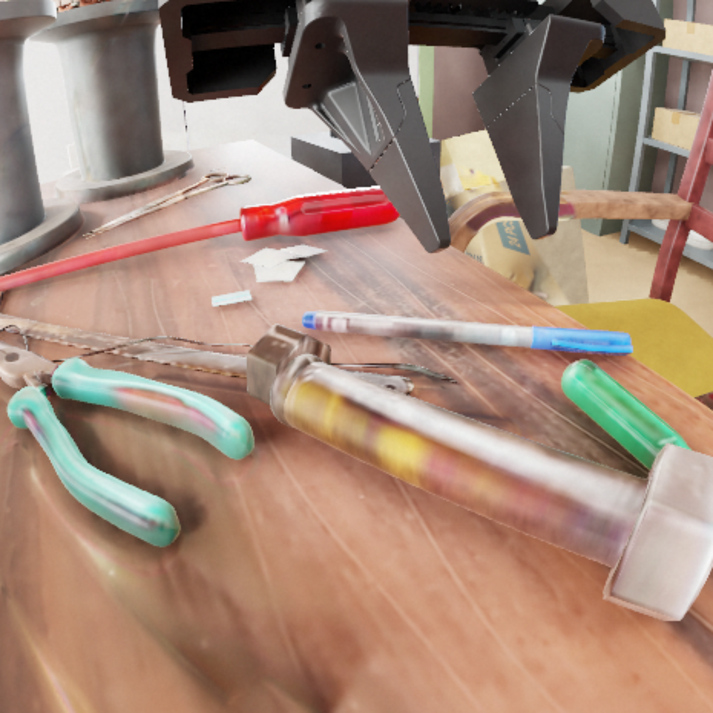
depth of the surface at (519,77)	5.9 in.
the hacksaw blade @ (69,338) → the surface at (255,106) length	33.6 in.
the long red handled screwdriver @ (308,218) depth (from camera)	11.4 in.
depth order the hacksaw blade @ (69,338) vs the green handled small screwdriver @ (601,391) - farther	The hacksaw blade.
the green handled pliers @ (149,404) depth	6.3 in.
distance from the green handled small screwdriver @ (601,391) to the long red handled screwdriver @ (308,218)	7.8 in.
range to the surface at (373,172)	6.2 in.
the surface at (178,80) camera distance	5.6 in.
